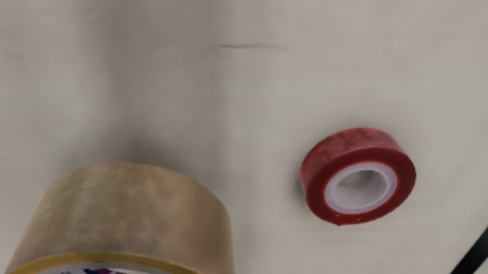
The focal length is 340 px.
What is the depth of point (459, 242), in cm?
23.5
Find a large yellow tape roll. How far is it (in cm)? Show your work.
Location: (72, 232)
Endpoints: (8, 262), (235, 262)
Apparent size = 235 - 8 = 227 px
Physical size ≈ 8.2 cm
Distance = focal length · physical size / apparent size = 340 · 8.2 / 227 = 12.3 cm
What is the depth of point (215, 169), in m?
0.200
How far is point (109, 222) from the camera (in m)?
0.116
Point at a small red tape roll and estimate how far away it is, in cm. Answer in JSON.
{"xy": [369, 145], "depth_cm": 16.7}
